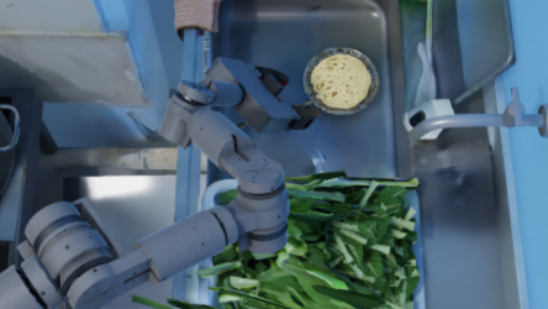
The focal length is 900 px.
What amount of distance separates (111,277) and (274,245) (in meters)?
0.295

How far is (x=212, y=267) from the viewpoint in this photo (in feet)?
5.843

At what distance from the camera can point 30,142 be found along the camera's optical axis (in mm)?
2221

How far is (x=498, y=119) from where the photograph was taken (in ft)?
5.041

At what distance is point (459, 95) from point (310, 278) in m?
0.517

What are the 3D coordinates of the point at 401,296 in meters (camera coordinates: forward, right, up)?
(1.734, 0.246, -0.272)

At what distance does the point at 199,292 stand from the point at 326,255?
0.966 feet

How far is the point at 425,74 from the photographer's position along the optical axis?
195.8 cm

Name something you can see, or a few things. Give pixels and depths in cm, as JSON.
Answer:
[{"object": "wire strainer", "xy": [342, 113], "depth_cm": 212.4}, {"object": "green leafy vegetables", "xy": [348, 256], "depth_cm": 166.4}, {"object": "noodles", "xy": [337, 84], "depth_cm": 211.9}]

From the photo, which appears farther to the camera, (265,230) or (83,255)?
(265,230)

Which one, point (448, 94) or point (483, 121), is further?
point (448, 94)

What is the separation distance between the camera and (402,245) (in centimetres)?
175.2

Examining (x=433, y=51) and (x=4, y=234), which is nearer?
(x=433, y=51)

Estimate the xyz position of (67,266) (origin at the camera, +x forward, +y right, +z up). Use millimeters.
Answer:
(1309, -298, -161)

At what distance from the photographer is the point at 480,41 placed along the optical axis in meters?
1.860

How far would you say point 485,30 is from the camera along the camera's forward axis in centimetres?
185.6

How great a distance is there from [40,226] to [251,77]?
65.6cm

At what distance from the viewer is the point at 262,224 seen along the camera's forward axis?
1449 millimetres
